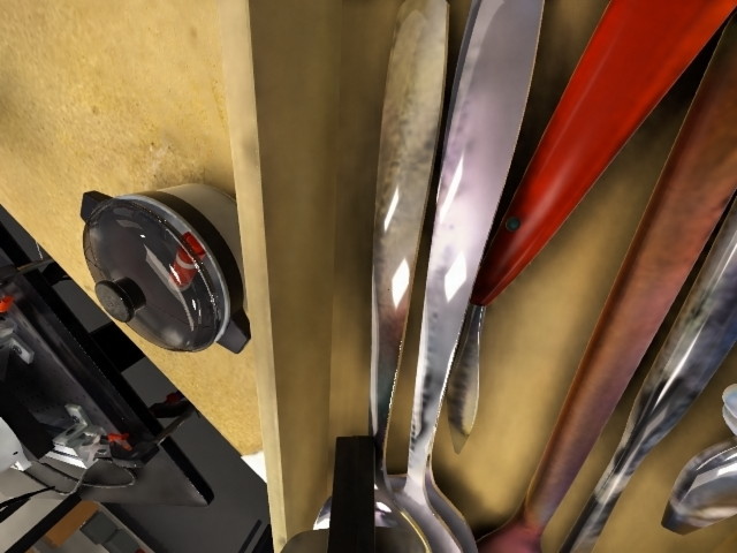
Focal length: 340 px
Q1. Which of the metal serving spoon at (417, 127) and the transparent pot lid at (164, 293) is at the greater distance from the camera?
A1. transparent pot lid

Q2. If I'm looking through this camera, how far away is the brown utensil at (703, 190)? Report lengths in centimetres.
A2. 6.7

Q3. Work out how far the red handled utensil at (612, 105) is from the camera's viewpoint. Report lengths in centimetres.
A3. 6.6

Q4. what depth is the spot at (274, 349) at
Report lengths in centimetres.
A4. 9.1

Q5. Depth reading at the spot at (691, 354)? Report lengths in centimetres.
A5. 8.1

Q6. Tell me if the spot at (143, 174) is farther away than the spot at (443, 222). (yes/no)
A6. Yes

